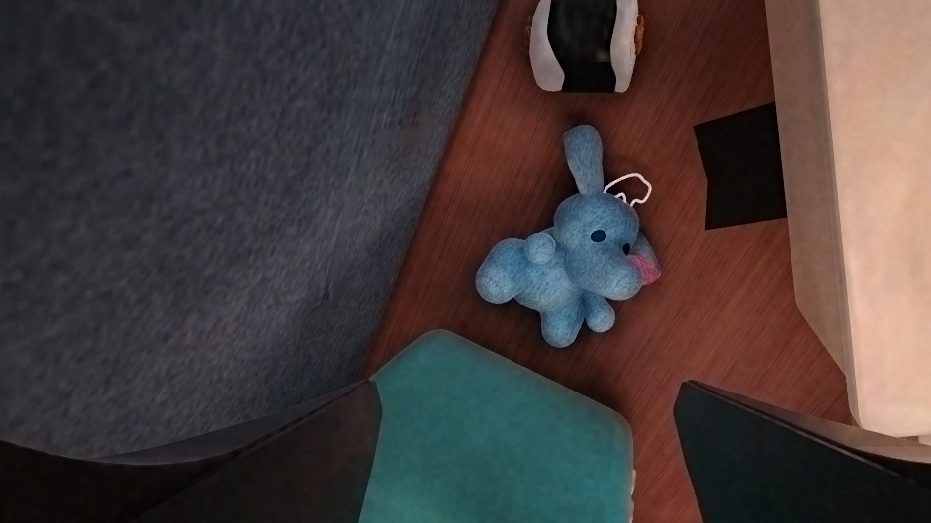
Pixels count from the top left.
Right now, the blue stuffed animal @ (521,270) is 0.101 meters from the gripper tips.
Centering the tool tip on point (721,355) calls for a sideways translation of 0.091 meters to the right.
In the pointing direction, the distance still to close between the jaws and point (721,355) is 0.091 meters.
The forward distance from the fingertips along the tool axis to point (721,7) is 0.155 meters.
Point (668,85) is located 0.158 meters from the end effector's fingertips.
